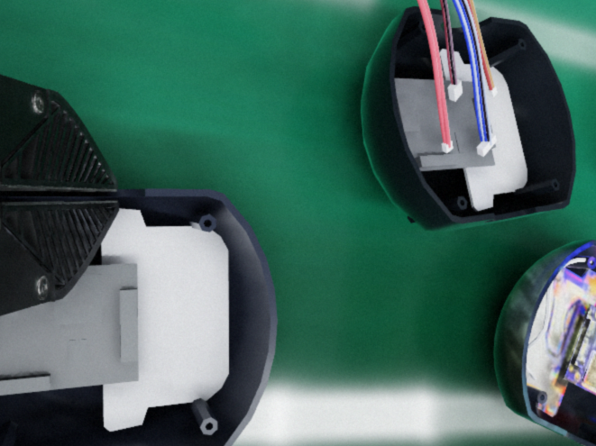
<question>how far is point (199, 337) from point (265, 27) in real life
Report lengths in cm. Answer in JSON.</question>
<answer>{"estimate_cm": 14.0}</answer>
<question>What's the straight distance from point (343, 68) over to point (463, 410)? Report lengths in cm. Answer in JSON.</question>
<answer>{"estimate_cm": 18.1}</answer>
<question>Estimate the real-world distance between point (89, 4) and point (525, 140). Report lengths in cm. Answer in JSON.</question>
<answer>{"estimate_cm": 20.7}</answer>
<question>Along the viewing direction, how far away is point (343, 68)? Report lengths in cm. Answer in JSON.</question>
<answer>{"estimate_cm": 28.1}</answer>
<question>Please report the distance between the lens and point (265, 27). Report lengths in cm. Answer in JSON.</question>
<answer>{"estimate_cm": 26.8}</answer>
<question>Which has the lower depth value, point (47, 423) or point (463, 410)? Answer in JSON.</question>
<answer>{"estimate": "point (47, 423)"}</answer>
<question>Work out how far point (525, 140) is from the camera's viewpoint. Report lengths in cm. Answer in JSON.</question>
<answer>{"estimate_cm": 29.3}</answer>
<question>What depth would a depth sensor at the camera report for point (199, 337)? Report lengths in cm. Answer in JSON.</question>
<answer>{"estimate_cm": 21.7}</answer>
